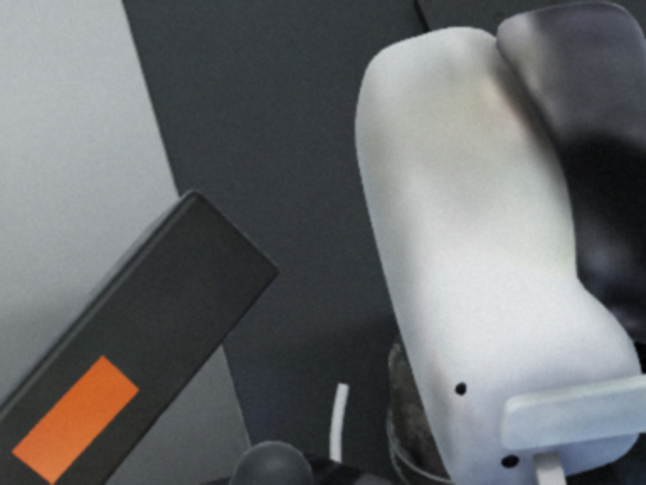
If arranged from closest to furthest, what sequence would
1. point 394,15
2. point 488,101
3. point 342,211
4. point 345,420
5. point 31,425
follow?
1. point 31,425
2. point 488,101
3. point 345,420
4. point 342,211
5. point 394,15

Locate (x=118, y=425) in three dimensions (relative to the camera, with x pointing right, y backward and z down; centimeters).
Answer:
(-5.0, -69.3, 4.5)

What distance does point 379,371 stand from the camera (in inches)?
47.79

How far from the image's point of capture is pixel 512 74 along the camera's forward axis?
1.090 meters

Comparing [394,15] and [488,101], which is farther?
[394,15]

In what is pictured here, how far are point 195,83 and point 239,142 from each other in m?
0.049

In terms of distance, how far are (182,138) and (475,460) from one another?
0.355 m

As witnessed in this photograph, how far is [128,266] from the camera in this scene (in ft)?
2.337

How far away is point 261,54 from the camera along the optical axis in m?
1.367

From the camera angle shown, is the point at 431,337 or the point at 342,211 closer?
the point at 431,337

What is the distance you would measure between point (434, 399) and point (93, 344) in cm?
33.6

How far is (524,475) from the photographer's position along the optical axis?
1.031 metres

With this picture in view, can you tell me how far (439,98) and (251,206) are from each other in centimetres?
23.4

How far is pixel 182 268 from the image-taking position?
71.9 cm

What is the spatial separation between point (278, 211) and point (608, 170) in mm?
284

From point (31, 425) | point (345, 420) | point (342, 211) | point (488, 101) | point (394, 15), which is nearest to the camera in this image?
point (31, 425)

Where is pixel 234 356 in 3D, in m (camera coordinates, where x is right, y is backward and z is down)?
(-0.038, -1.229, 0.049)

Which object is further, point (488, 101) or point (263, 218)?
point (263, 218)

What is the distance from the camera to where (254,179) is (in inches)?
51.42

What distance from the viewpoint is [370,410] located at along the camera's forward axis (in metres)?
1.199

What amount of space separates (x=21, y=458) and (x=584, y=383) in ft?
1.200

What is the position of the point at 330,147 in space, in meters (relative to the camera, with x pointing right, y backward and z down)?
(0.004, -1.316, -0.044)

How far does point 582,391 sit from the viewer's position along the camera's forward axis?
3.284 ft
